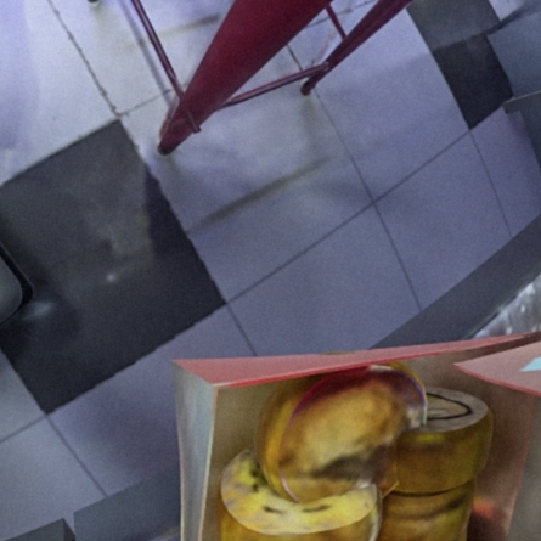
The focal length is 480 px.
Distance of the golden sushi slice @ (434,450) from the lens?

12.0 cm.

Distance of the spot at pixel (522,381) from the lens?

8.4 cm.

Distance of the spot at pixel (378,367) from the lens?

12.3 cm.

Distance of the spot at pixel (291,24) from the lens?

49.0 cm.

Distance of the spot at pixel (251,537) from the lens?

10.6 cm.

